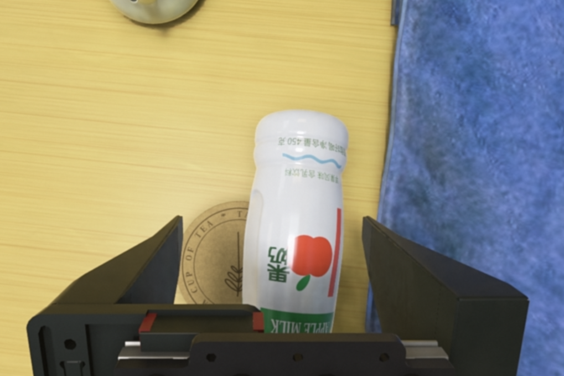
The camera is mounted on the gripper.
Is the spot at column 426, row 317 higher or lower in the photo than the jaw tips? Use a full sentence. In the photo, the spot at column 426, row 317 appears lower than the jaw tips.
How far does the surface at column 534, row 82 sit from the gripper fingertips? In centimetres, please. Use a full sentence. The gap between the jaw tips and the surface at column 534, row 82 is about 23.4 cm.
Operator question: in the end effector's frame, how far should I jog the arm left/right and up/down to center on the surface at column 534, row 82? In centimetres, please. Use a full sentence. Aligning the claw with the surface at column 534, row 82 in the gripper's own frame takes 19.3 cm right and 7.9 cm up.
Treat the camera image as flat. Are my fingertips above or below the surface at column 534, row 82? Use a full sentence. In the camera image, the fingertips are below the surface at column 534, row 82.
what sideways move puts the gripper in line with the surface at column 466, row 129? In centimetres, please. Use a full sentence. The side offset from the fingertips to the surface at column 466, row 129 works out to 14.9 cm right.
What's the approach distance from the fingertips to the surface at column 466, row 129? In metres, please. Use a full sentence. Ignoring sideways offset, the surface at column 466, row 129 is ahead of the fingertips along the gripper's axis by 0.106 m.
